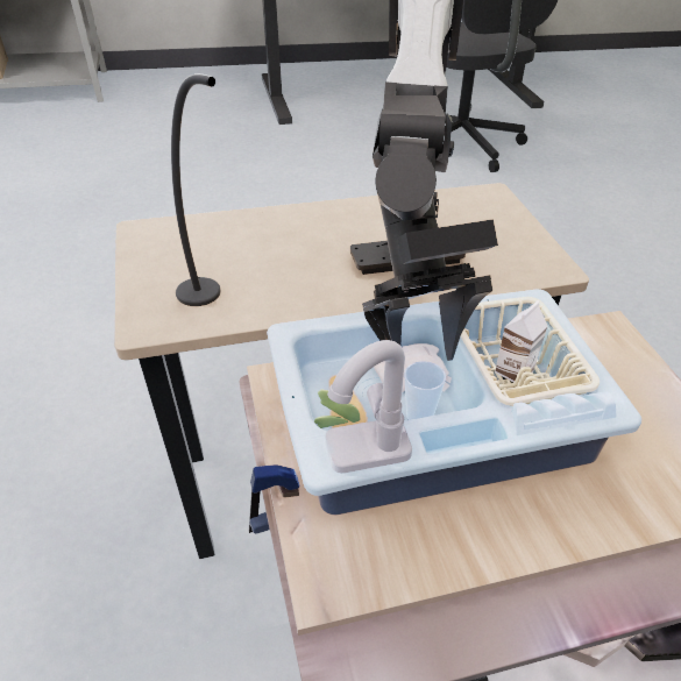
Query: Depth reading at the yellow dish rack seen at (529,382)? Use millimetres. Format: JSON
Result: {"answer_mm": 756}
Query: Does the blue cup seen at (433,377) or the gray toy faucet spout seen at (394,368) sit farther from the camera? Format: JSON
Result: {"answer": "blue cup"}
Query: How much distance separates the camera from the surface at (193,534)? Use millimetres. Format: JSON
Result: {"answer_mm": 1355}
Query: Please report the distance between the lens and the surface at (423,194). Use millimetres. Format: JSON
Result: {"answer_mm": 591}
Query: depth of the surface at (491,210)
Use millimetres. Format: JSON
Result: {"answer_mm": 1282}
